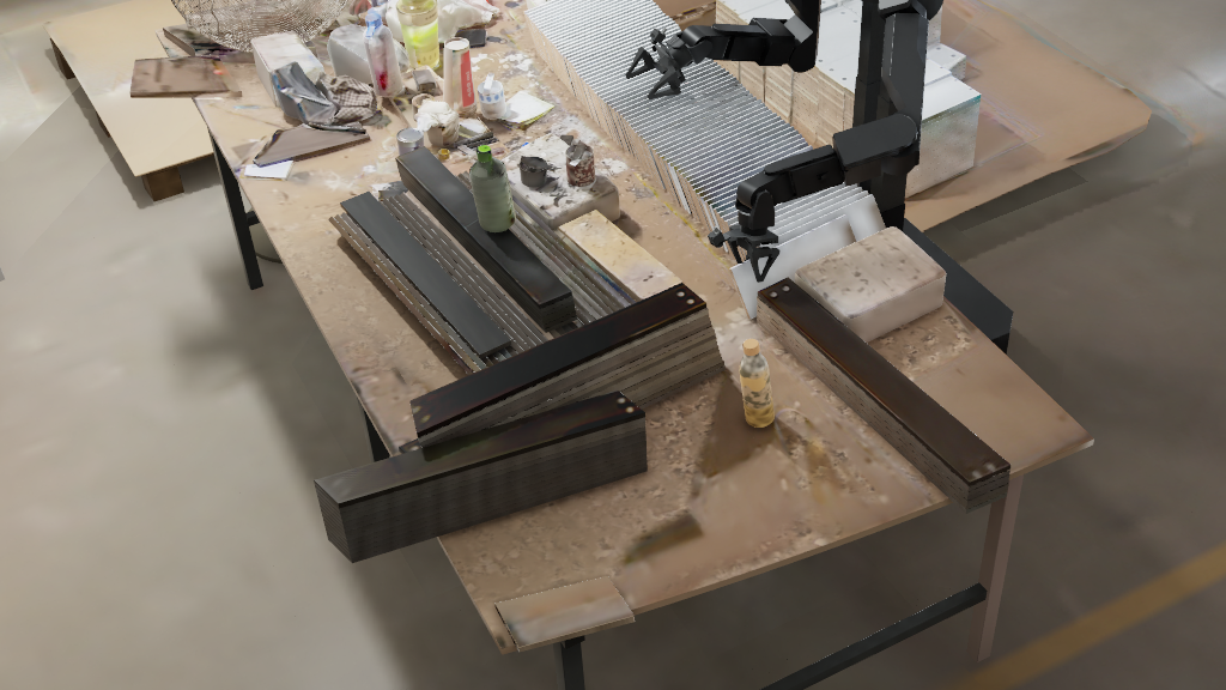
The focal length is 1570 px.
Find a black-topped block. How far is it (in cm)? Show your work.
Pixel: (547, 433)
Endpoints: (325, 494), (633, 403)
Apparent size = √((633 − 325)² + (494 − 403)²) = 321 px
Actual size ≈ 59.6 cm
Depth = focal length × actual size ÷ apparent size = 1570 × 59.6 ÷ 321 = 291.5 cm
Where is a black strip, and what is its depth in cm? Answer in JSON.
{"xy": [419, 159], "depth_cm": 362.8}
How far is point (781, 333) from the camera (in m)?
3.286
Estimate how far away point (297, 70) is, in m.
3.981
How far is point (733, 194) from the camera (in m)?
3.546
